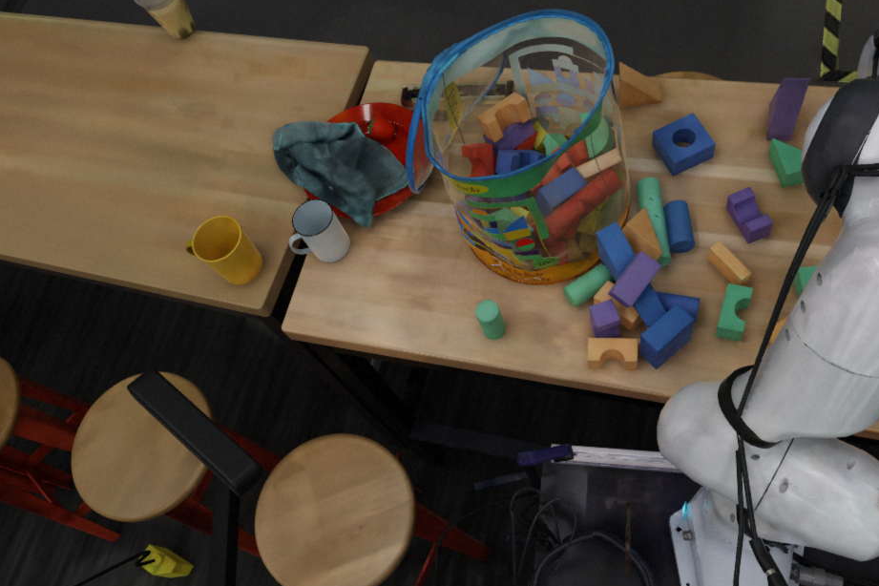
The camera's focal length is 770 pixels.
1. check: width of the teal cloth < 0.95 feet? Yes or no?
Yes
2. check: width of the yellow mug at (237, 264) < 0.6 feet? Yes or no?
Yes
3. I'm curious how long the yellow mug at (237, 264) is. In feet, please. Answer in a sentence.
That's around 0.4 feet.
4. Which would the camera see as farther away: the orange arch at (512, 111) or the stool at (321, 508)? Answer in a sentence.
The stool is further away.
